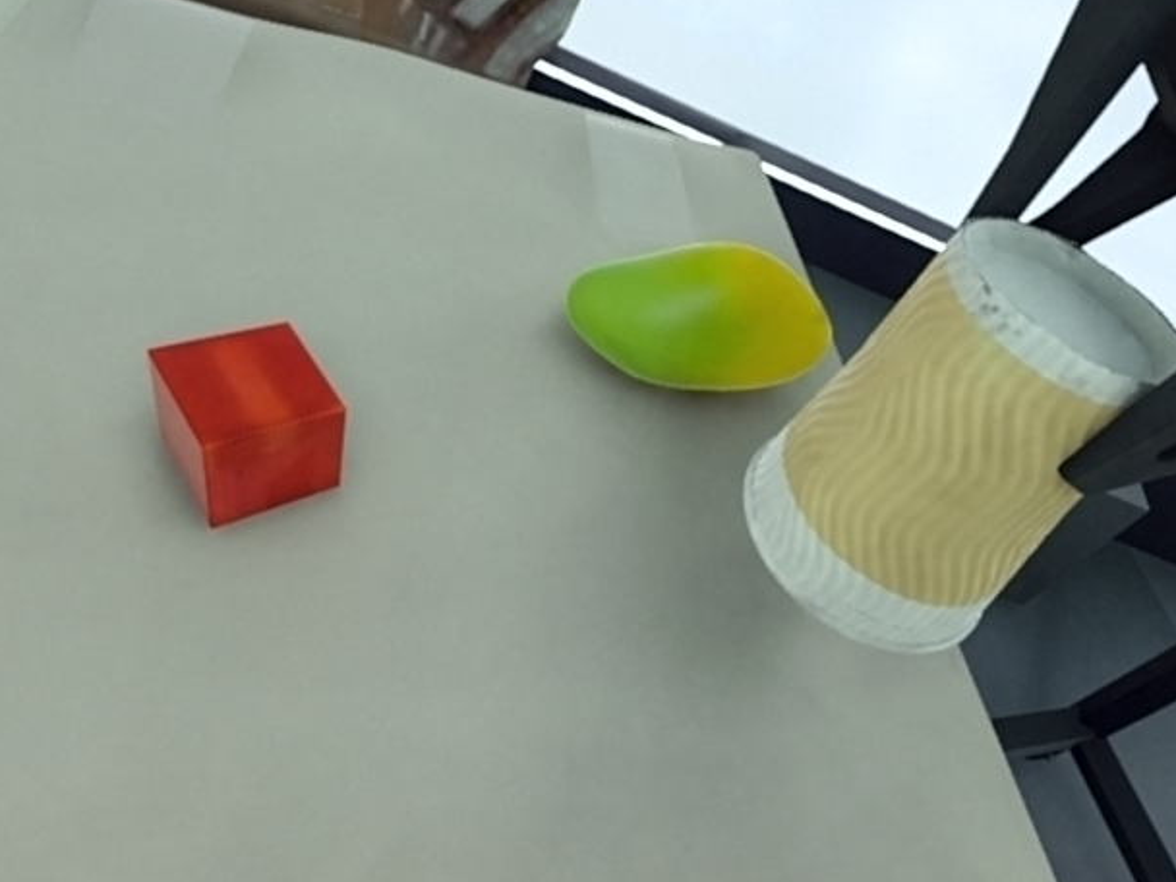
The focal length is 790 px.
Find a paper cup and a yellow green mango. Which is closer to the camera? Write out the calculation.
Paper cup: pixel (911, 463), depth ~ 16.2 cm
Yellow green mango: pixel (664, 308), depth ~ 30.9 cm
Depths: 16.2 < 30.9
Answer: paper cup
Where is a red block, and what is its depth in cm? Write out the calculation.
Position in the image: (213, 418)
Edges: (224, 332), (281, 506)
Apparent size = sqrt((281 - 224)**2 + (506 - 332)**2) = 183 px
Physical size ~ 5.4 cm
Depth = focal length * physical size / apparent size = 790 * 5.4 / 183 = 23.3 cm
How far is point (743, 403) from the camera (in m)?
0.357
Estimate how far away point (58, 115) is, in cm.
32.1
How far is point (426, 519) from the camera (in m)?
0.261
